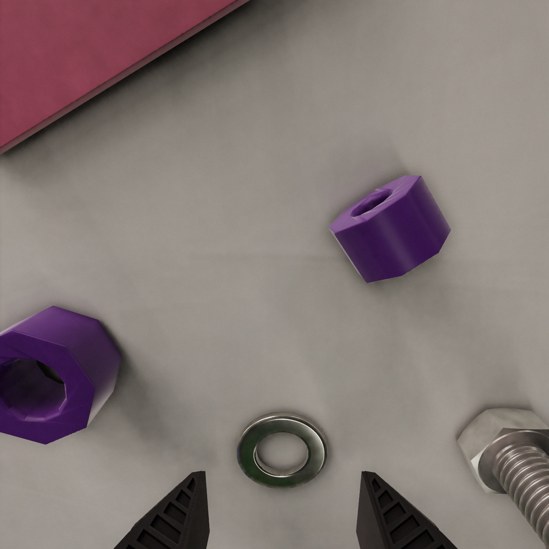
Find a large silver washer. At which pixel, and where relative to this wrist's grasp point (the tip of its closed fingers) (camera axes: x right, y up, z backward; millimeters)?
[255,468], offset (-10, -1, -19)

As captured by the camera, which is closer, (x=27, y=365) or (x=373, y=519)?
(x=373, y=519)

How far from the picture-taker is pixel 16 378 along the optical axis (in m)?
0.115

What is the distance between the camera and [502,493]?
0.425 ft

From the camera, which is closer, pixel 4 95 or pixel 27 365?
pixel 4 95

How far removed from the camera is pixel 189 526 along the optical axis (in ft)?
0.310

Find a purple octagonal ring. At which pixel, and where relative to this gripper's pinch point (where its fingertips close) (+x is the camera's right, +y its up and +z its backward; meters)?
(64, 404), offset (-0.070, 0.035, 0.010)

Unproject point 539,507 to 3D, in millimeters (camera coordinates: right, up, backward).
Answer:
(82, -72, -104)

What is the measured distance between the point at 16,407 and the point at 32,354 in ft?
0.076

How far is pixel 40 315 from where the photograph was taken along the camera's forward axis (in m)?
0.112

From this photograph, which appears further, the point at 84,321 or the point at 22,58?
the point at 84,321

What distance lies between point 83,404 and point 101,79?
9.7 cm

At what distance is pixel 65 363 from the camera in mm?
104

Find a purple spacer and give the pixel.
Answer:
(395, 243)

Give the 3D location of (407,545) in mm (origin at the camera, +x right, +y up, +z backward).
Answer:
(36, -73, -91)

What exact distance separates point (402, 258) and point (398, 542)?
0.076 meters

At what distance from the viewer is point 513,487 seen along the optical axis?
11.5 cm

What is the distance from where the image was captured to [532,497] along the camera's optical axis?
0.107m

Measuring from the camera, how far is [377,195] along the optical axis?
101 millimetres

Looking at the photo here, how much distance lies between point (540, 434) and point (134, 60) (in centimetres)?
17.9
